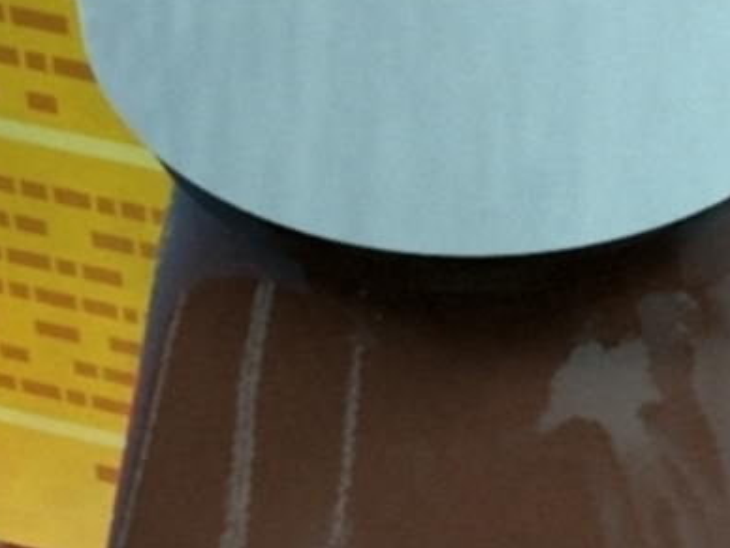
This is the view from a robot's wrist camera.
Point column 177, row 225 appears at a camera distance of 0.107 metres.
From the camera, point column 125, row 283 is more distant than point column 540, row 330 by 0.106 metres.
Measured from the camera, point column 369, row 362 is 0.098 metres away.
